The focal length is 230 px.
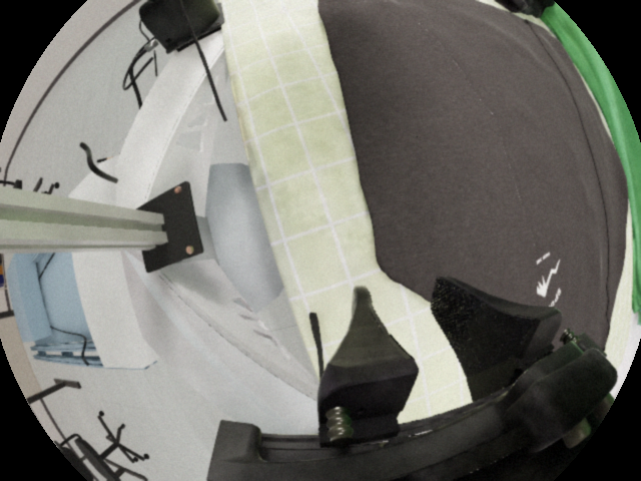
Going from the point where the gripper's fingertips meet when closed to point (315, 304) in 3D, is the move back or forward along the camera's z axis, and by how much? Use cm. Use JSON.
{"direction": "forward", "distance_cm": 6.6}

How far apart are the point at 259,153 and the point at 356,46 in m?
0.152

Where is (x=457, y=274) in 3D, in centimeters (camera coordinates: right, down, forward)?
(11.5, 2.8, 17.0)

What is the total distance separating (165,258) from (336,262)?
0.562 feet

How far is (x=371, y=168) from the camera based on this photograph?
0.176 meters

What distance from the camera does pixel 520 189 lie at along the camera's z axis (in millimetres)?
169

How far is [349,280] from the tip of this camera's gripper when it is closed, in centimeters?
6.8

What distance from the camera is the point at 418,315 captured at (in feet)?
0.583

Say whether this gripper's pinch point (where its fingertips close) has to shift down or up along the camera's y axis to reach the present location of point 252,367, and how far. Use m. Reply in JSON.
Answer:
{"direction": "down", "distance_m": 0.096}

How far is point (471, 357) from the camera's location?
78 mm

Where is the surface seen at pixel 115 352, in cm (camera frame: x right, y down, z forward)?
(-30.6, 16.7, 21.8)

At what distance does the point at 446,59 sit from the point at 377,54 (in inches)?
3.15

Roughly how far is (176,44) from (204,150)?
17.7 centimetres

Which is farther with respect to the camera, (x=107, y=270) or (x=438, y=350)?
(x=107, y=270)

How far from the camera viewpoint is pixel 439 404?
0.174 metres

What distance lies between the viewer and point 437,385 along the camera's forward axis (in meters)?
0.175

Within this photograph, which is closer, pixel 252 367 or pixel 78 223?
pixel 78 223

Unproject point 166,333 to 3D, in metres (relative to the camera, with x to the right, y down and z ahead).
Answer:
(-0.171, 0.103, 0.203)

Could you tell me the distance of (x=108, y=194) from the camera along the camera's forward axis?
0.724 feet

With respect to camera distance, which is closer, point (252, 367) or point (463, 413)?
point (463, 413)

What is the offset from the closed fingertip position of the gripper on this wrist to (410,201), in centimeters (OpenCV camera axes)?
(2.8, -5.9, 5.6)

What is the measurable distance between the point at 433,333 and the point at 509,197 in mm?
147

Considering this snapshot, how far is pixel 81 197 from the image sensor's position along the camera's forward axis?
22.6 cm

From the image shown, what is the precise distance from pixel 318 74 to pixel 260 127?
8.0 centimetres

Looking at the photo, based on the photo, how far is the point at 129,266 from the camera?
0.208 meters

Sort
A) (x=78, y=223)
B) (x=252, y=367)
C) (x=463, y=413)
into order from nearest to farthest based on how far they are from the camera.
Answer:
1. (x=463, y=413)
2. (x=78, y=223)
3. (x=252, y=367)

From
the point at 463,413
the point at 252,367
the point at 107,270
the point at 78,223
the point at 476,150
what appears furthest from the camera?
the point at 107,270
